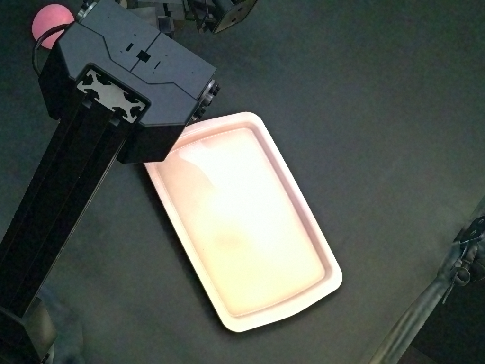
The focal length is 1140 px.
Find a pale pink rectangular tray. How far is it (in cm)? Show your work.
Pixel: (224, 162)
Edge pixels: (194, 123), (290, 316)
Apparent size = sqrt((290 - 194)^2 + (316 - 123)^2) = 216 px
Physical size: about 22.8 cm
Depth = focal length * physical size / apparent size = 1140 * 22.8 / 216 = 120.3 cm
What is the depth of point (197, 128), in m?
1.207
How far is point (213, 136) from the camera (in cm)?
122.1
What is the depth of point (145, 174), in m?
1.182
